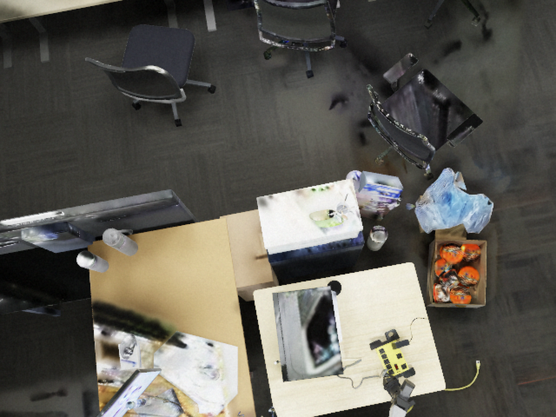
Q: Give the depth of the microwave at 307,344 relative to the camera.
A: 2.68 m.
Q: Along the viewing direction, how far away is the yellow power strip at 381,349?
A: 2.88 m.
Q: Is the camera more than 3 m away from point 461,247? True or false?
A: True.
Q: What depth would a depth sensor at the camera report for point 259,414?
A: 3.66 m.
